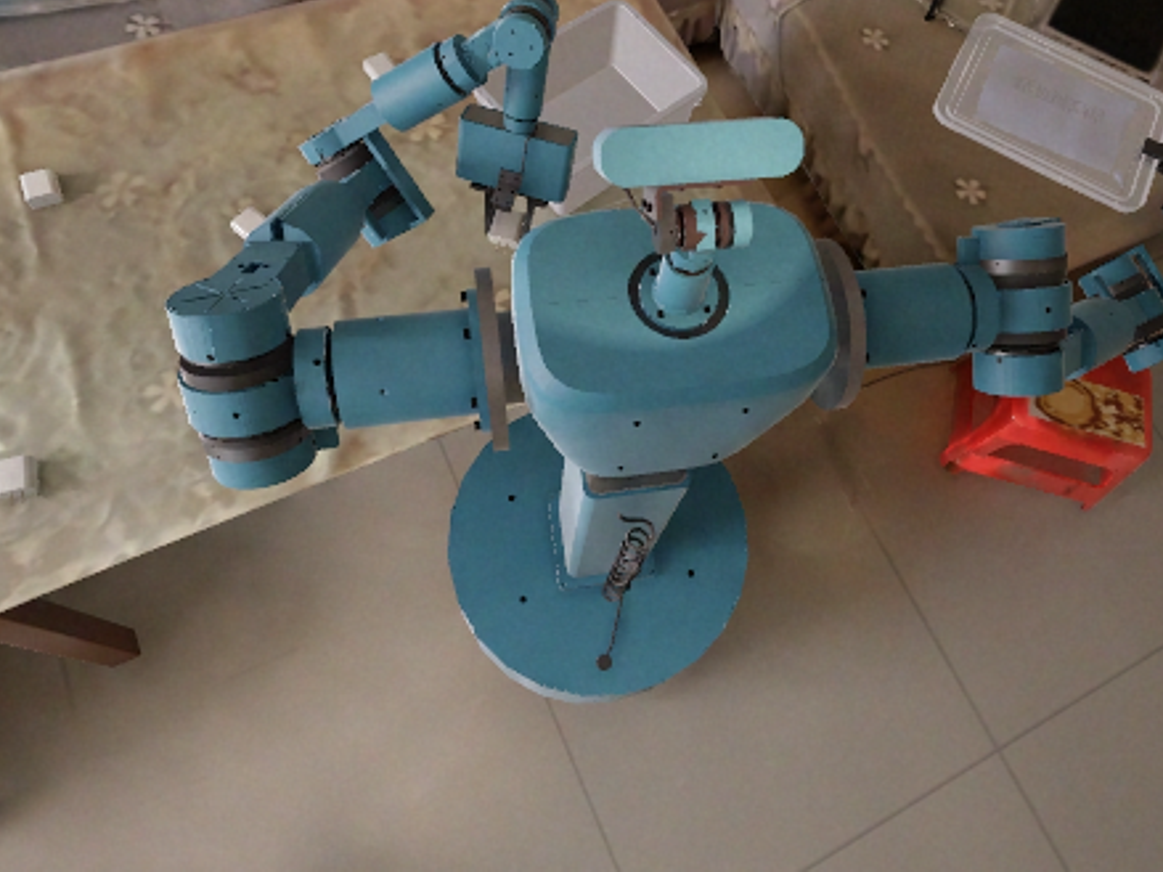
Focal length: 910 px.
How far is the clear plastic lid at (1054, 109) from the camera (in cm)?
123.8
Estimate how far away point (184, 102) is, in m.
1.416
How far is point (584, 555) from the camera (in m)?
1.461
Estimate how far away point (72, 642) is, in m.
1.517
